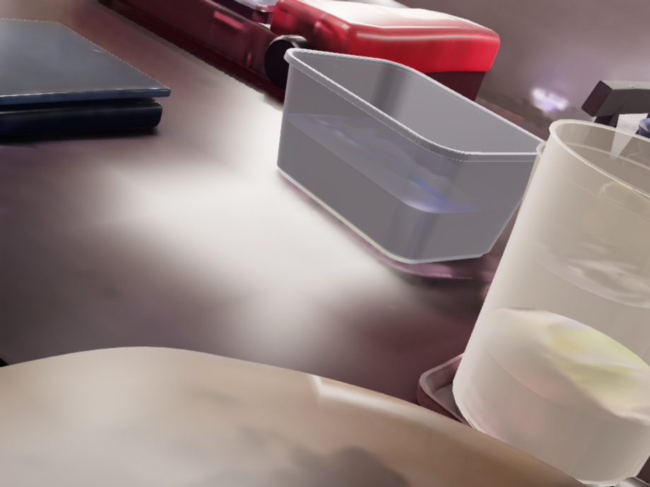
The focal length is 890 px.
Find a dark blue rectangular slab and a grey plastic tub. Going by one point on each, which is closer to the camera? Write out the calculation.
Dark blue rectangular slab: pixel (85, 75), depth ≈ 52.6 cm
Grey plastic tub: pixel (410, 142), depth ≈ 46.6 cm
Compare the depths: 46.6 < 52.6
Answer: grey plastic tub
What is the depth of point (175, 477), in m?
0.235
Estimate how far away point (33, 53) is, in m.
0.533
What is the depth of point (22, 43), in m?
0.545
